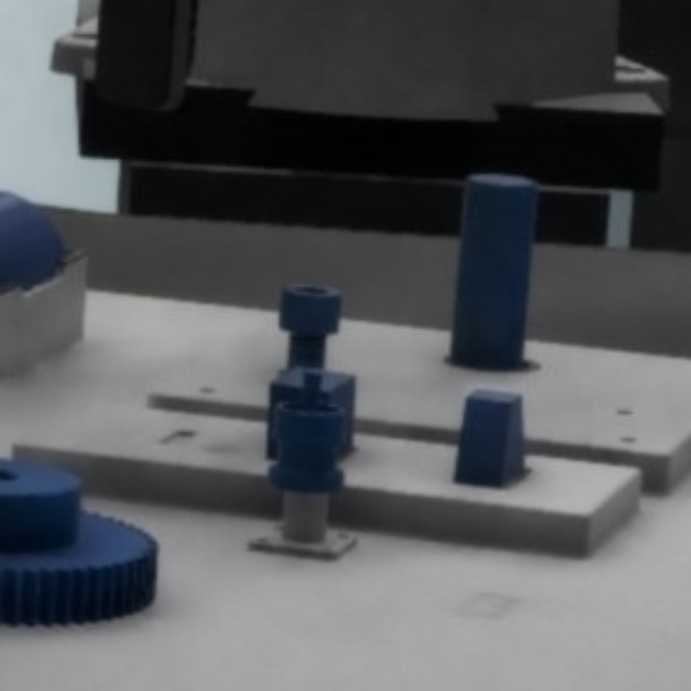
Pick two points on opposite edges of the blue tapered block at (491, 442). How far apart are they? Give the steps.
Physical span: about 2.0 cm
Edge pixels: (486, 487), (498, 392)
Span in pixels = sqrt((498 - 486)^2 + (487 - 392)^2) = 96 px
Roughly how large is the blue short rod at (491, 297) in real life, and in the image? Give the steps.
Physical span: about 4.2 cm
Edge pixels: (485, 369), (502, 176)
Span in pixels = sqrt((502 - 485)^2 + (369 - 176)^2) = 194 px
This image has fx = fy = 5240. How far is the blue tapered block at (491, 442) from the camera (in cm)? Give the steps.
Distance from the camera = focal length * physical span / span in pixels = 5240 * 2.0 / 96 = 109.2 cm
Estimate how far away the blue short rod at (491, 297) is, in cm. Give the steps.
Distance from the camera = focal length * physical span / span in pixels = 5240 * 4.2 / 194 = 113.4 cm
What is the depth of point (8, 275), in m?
1.147
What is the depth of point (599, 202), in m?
1.529
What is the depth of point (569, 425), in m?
1.086
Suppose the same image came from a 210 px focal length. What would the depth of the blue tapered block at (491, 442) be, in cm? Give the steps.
Distance from the camera = focal length * physical span / span in pixels = 210 * 2.0 / 96 = 4.4 cm
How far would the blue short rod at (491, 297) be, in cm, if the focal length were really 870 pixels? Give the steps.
Distance from the camera = focal length * physical span / span in pixels = 870 * 4.2 / 194 = 18.8 cm
